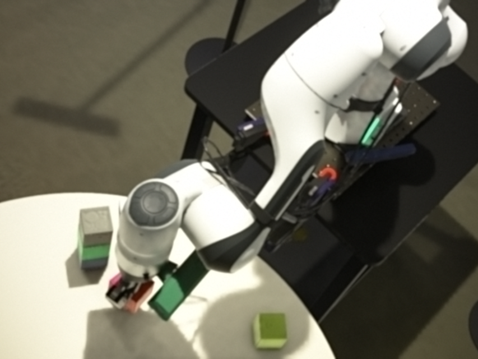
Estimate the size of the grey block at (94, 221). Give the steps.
Physical size ≈ 7.2 cm
Opposite edges: (93, 207), (98, 245)
Size in the image = √((98 − 93)² + (245 − 207)²) = 38 px
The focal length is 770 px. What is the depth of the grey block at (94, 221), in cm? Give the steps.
Depth = focal length × physical size ÷ size in the image = 770 × 7.2 ÷ 38 = 145.9 cm
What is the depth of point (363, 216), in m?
1.66
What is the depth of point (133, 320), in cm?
145.9
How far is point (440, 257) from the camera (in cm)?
258.7
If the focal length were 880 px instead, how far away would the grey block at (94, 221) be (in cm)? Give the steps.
Depth = focal length × physical size ÷ size in the image = 880 × 7.2 ÷ 38 = 166.7 cm
